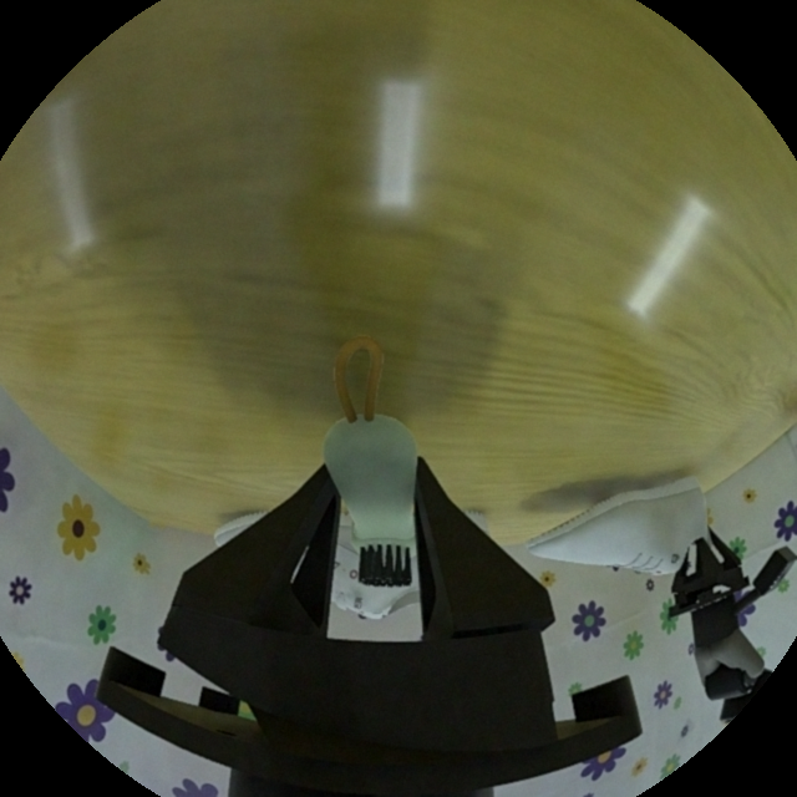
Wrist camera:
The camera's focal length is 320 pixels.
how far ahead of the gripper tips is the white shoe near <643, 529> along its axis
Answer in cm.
2.1 cm.
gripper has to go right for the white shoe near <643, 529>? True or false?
True.
